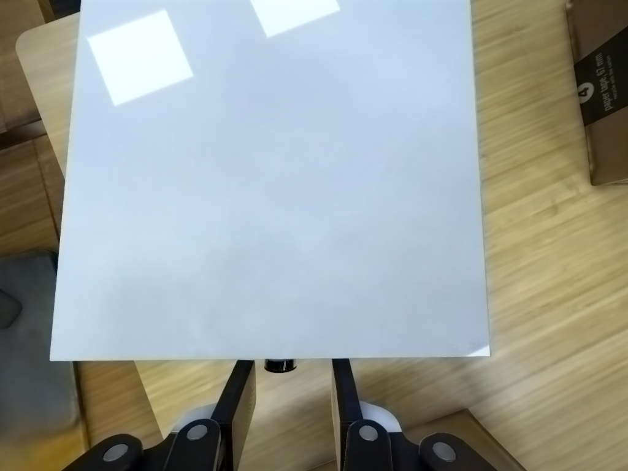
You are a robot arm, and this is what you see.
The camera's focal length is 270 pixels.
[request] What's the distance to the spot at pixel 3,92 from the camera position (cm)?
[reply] 33.3
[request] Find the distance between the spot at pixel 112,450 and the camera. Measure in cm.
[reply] 7.0
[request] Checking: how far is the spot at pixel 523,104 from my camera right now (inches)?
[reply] 11.3
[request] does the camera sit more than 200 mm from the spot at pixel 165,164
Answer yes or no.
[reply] No.
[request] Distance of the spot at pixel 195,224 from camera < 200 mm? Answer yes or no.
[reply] Yes.
